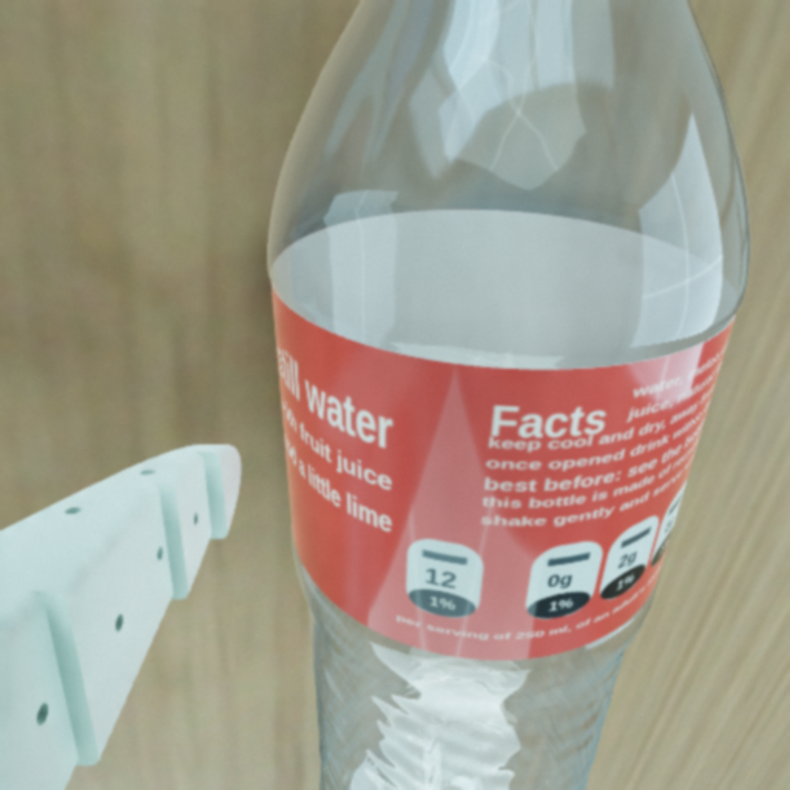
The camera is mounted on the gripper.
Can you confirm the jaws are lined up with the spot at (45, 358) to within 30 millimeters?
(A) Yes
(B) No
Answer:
B
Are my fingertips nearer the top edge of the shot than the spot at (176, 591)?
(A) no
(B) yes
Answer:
B
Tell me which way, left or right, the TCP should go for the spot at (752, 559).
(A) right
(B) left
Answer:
A
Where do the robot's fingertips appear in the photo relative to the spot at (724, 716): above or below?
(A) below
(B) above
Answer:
B
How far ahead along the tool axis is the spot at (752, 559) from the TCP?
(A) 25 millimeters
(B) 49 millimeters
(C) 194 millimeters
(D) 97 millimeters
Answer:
D
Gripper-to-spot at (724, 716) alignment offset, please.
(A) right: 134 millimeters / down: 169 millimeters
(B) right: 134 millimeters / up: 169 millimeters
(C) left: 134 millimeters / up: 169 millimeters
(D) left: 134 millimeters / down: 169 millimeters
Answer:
A
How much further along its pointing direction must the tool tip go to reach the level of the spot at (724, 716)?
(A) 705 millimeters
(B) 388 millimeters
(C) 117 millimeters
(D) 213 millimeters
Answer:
C
